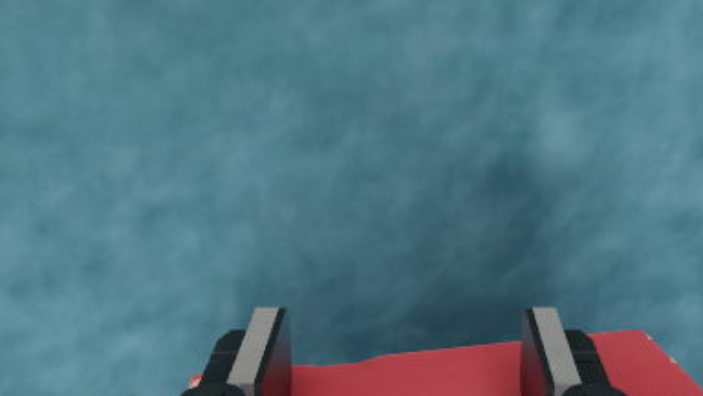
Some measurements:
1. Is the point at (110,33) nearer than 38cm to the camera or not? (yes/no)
Yes
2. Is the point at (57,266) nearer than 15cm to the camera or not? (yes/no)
No
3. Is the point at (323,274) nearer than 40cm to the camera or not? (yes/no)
Yes
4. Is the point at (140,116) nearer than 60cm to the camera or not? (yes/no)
Yes
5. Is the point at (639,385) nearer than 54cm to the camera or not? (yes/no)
Yes
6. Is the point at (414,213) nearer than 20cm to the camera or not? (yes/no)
No
